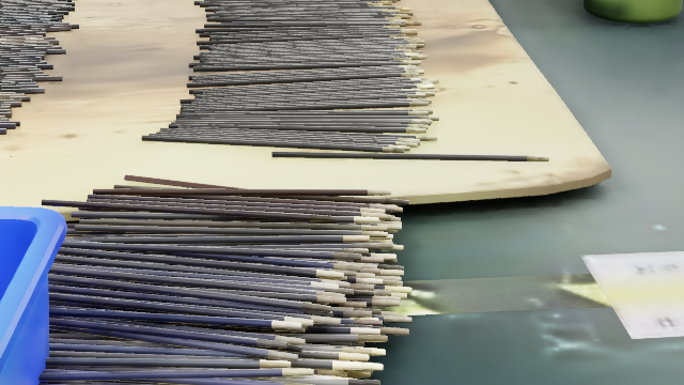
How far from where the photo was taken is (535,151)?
0.537 metres

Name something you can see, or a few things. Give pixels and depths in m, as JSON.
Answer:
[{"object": "thin dark stick", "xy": [526, 156], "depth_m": 0.526}, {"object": "thin dark sticks", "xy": [268, 206], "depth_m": 0.479}, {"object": "thin rods", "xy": [4, 98], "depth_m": 0.610}]

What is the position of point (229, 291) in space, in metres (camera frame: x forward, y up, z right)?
(0.412, -0.037, -0.042)

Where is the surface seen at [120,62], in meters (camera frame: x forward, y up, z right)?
(0.673, 0.079, -0.135)

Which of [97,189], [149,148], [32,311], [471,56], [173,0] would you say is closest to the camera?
[32,311]

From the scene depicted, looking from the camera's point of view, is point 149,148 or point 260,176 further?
point 149,148

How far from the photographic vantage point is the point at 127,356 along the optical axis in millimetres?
389

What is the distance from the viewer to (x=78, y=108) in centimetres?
60.2

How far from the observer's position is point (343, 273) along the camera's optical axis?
420mm

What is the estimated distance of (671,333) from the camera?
0.419 meters

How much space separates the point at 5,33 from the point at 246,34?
157 mm

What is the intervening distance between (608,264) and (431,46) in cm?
26.1

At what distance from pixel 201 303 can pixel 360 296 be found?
6.1 centimetres

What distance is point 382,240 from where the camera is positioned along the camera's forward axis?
1.536ft

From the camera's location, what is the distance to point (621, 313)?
1.415 ft

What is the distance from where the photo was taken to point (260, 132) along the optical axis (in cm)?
56.0

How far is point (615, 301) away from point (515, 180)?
0.089m

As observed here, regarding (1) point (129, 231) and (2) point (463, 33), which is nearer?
(1) point (129, 231)
